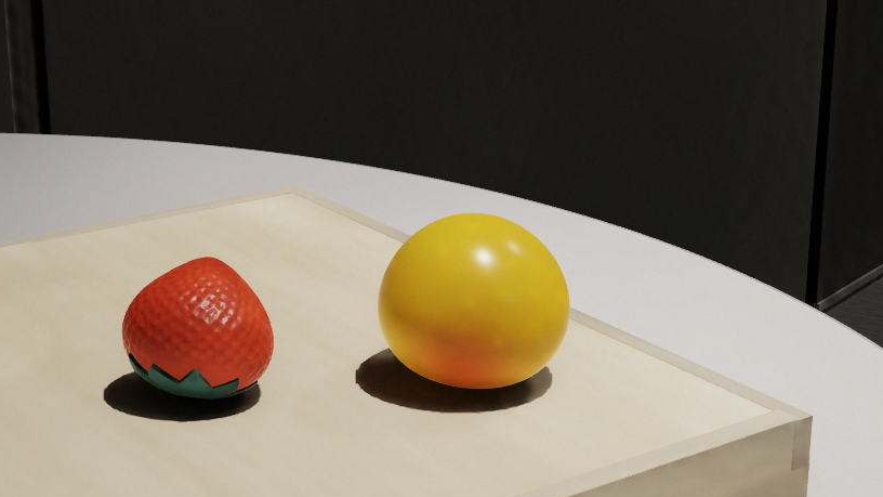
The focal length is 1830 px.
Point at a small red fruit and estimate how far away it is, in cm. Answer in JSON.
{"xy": [197, 305], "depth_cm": 55.2}
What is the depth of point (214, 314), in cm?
55.2
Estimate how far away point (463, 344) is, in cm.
55.5
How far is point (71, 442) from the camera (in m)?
0.542
